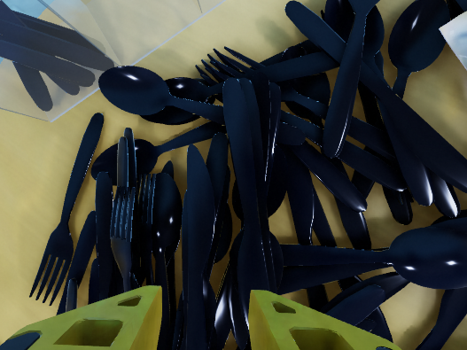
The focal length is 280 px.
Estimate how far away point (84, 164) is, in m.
0.21
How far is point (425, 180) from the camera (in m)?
0.15
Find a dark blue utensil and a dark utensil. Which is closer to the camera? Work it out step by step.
Dark blue utensil: at (252, 102), depth ≈ 15.9 cm
Dark utensil: at (120, 158), depth ≈ 18.9 cm
Depths: 15.9 < 18.9
Answer: dark blue utensil
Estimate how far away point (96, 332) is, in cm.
6.6
